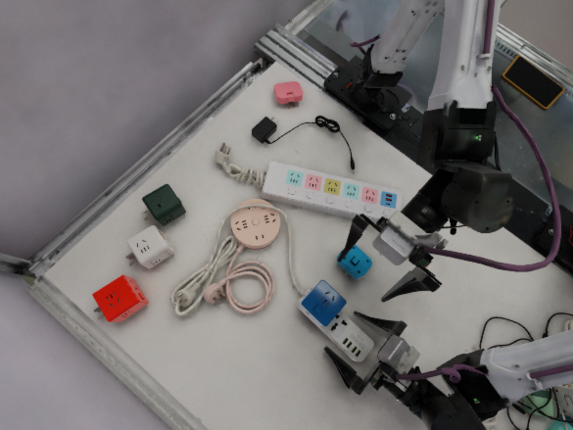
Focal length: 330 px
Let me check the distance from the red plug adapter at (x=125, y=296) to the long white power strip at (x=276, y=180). 36.2 cm
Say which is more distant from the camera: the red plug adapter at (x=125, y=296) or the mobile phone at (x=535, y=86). the mobile phone
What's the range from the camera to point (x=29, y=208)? 60.5 cm
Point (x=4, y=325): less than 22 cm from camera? nope
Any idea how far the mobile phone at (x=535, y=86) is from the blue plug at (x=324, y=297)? 83.0 cm
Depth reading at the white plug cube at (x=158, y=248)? 60.8 cm
